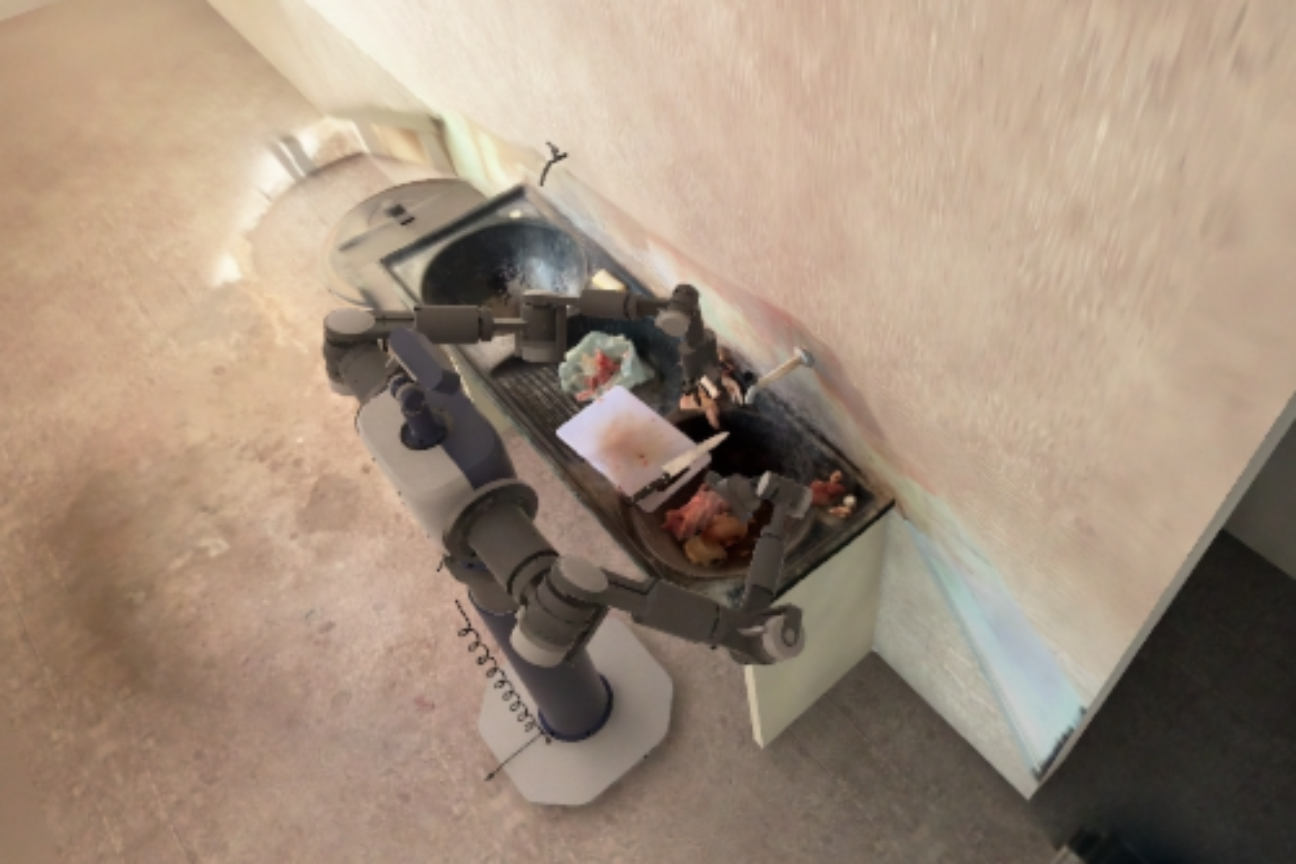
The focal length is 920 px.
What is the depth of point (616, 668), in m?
2.666
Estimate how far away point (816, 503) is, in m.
2.043
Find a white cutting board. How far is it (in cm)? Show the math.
Pixel: (629, 433)
Edge pixels: (598, 470), (651, 408)
Size in pixels = √((651 - 598)² + (470 - 408)²) = 82 px
Real size ≈ 20.6 cm
Depth = focal length × real size / size in pixels = 920 × 20.6 / 82 = 231.1 cm
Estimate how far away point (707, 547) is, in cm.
218.2
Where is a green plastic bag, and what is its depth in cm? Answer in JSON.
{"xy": [578, 386], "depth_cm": 236.0}
